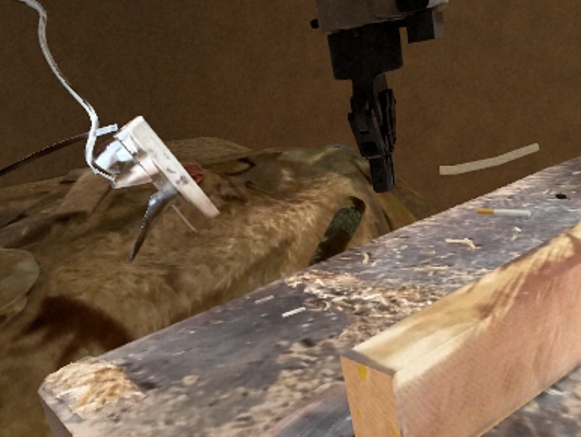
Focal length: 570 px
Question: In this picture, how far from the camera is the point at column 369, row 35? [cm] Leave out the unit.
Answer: 56.5

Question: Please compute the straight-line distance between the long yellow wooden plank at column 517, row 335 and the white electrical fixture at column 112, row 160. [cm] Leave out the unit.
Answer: 43.0

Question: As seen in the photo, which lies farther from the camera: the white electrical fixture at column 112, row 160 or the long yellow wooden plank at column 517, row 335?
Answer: white electrical fixture

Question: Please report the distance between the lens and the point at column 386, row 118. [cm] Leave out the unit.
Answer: 60.0

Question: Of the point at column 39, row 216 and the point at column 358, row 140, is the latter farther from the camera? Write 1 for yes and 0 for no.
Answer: 0

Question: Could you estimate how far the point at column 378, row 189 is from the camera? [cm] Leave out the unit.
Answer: 63.5

